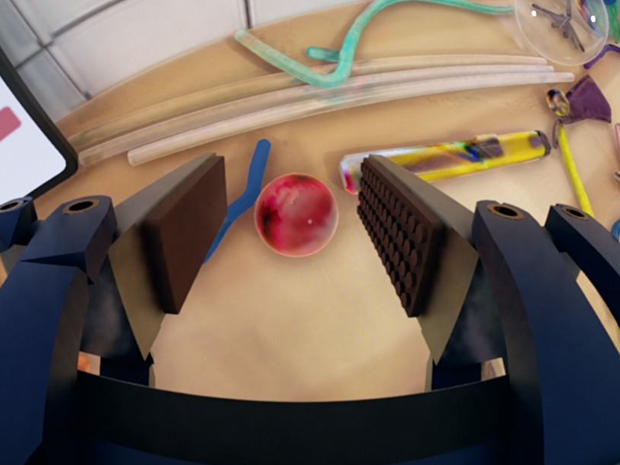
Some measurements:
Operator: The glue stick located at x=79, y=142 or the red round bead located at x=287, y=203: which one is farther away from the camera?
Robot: The glue stick.
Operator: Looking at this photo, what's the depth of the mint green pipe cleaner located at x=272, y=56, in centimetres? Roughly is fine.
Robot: 12 cm.
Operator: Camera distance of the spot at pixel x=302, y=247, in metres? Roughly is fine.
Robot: 0.10 m.
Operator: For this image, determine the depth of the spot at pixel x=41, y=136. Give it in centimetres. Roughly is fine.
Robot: 9 cm.
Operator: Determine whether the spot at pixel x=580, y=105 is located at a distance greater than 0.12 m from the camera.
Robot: Yes.
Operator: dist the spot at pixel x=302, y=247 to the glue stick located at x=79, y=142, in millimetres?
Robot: 121 mm.
